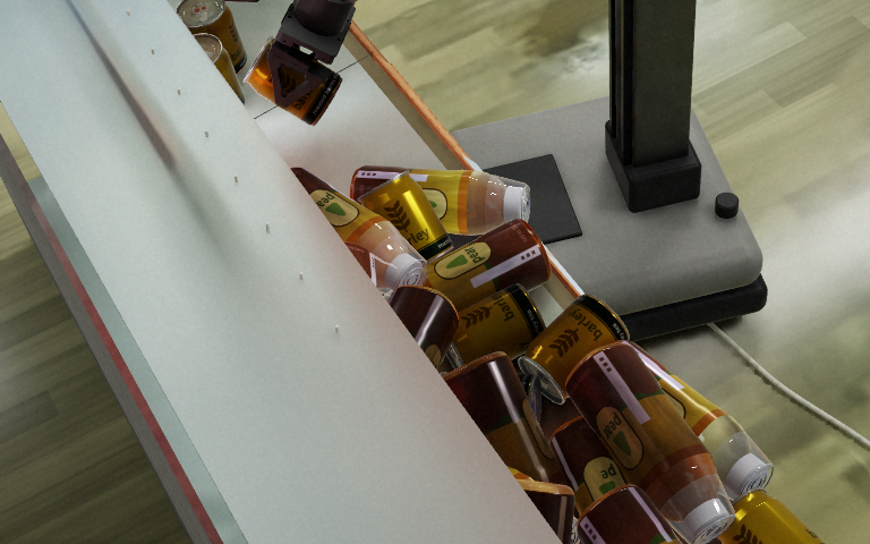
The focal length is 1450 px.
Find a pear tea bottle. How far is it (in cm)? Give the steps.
Location: (702, 516)
Edges: (587, 354), (719, 535)
Size in pixels = sqrt((719 - 587)^2 + (535 - 354)^2) = 224 px
Physical size: about 19.1 cm
Distance from the camera = focal length * physical size / size in pixels = 1450 * 19.1 / 224 = 123.6 cm
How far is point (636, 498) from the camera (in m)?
1.191
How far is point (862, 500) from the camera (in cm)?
234.3
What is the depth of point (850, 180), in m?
2.767
